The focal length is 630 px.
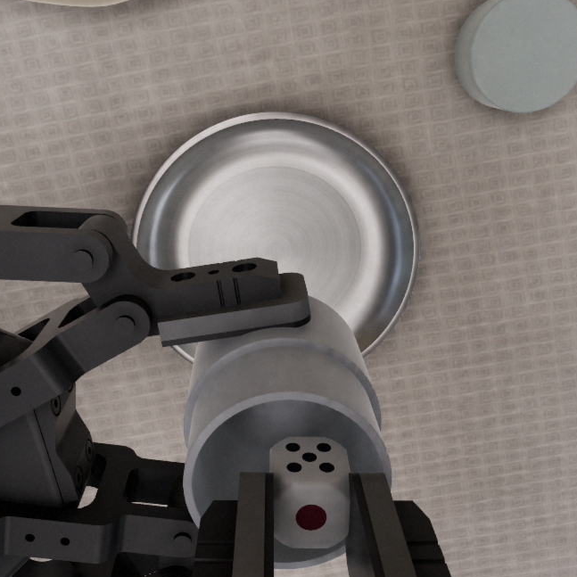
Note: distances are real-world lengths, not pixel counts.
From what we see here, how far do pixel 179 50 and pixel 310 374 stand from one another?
0.635 ft

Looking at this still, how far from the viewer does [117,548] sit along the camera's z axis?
0.174 m

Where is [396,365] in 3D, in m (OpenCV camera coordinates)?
(0.057, 0.040, 0.341)

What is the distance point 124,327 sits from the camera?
5.92 inches

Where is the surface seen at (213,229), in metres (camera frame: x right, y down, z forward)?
(-0.037, -0.029, 0.305)

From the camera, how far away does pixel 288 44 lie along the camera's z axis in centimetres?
27.7

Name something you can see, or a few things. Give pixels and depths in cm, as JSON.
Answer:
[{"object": "small white die", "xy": [320, 511], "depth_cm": 13.0}]

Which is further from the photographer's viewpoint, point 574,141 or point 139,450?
point 139,450

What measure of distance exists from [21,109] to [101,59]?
45mm

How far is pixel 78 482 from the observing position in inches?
6.79

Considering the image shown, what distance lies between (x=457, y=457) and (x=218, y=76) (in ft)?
0.802

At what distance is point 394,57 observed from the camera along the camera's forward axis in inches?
11.11

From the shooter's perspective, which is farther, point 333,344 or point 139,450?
point 139,450

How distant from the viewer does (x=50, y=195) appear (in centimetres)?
29.6

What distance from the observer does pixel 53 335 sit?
6.02 inches

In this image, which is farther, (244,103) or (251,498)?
(244,103)

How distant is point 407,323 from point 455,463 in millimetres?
91

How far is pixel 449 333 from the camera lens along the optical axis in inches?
13.23
